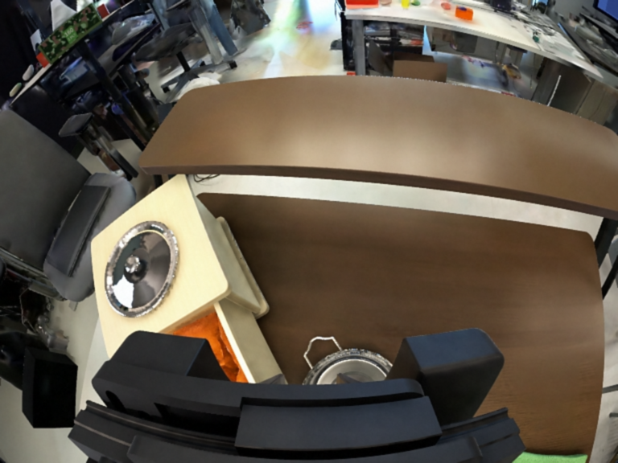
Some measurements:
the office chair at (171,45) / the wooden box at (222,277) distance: 1823 mm
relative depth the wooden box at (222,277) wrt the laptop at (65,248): -516 mm
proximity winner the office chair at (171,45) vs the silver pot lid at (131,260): the silver pot lid
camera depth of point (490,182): 188 mm
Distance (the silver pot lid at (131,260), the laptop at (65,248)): 888 mm
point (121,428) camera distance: 31 mm
